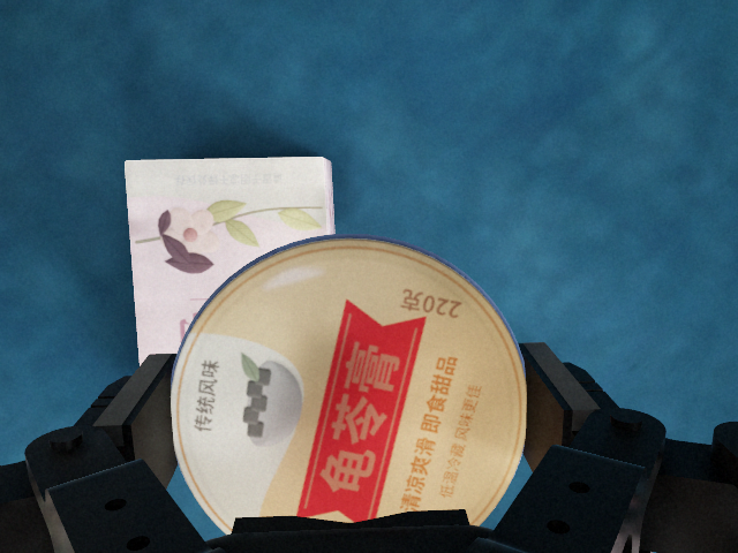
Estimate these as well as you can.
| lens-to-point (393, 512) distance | 141 mm |
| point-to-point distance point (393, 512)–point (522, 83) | 176 mm |
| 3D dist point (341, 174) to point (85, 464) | 175 mm |
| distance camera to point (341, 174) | 255 mm |
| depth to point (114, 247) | 257 mm |
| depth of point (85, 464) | 97 mm |
